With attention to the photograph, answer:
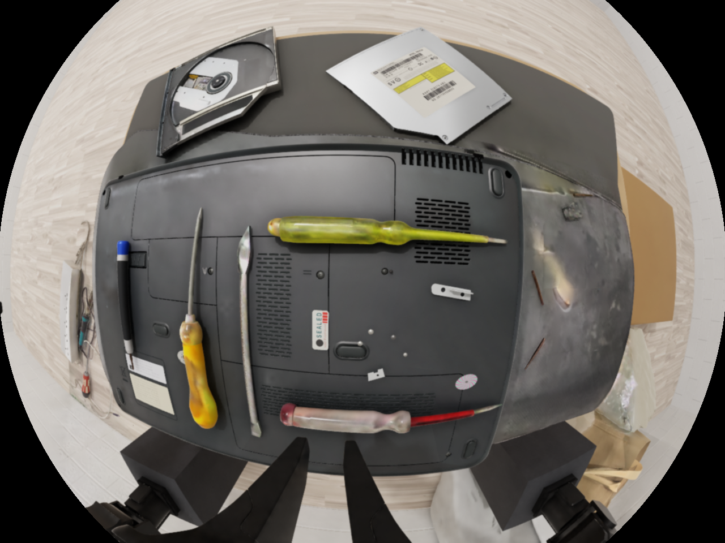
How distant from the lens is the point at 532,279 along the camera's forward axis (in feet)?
0.597

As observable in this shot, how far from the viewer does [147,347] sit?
147mm

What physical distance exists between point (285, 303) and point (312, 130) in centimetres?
14.1

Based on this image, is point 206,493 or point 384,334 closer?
point 384,334

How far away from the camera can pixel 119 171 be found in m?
0.181

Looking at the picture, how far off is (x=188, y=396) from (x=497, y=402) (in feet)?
0.774

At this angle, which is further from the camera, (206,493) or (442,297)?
(206,493)

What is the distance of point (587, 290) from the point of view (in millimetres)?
182

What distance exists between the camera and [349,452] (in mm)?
74

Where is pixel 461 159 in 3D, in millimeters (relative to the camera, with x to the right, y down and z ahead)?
(64, -72, 143)

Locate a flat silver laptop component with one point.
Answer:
(422,87)

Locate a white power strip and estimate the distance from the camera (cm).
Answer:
(77,275), 43.2 cm

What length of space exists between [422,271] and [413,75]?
0.183m

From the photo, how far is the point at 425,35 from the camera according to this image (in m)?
0.177

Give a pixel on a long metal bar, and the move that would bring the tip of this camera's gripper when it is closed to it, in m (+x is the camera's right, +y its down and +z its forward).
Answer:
(256,431), offset (-0.062, 0.045, 0.061)

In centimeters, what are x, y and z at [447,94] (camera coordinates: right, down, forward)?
(7.6, -15.8, 17.7)

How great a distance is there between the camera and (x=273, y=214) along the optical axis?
14.4 cm

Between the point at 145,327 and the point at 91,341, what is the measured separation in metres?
0.746

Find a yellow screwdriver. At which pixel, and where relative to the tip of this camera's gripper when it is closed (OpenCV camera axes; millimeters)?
[194, 362], offset (-96, -11, 47)

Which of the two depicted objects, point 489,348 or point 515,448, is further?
point 515,448

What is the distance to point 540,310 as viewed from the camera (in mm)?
183
